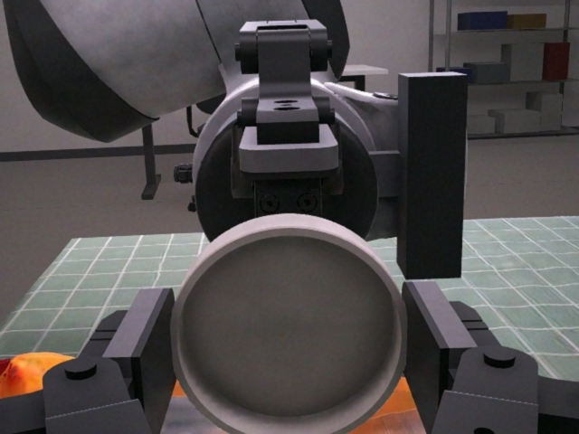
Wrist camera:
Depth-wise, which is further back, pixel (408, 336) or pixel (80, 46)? pixel (80, 46)
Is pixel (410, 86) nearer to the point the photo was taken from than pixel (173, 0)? yes
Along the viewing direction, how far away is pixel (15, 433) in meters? ~0.103 m
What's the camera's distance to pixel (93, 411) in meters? ~0.089 m
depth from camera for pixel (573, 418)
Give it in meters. ~0.103 m
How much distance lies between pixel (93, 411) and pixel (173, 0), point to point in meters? ~0.294 m
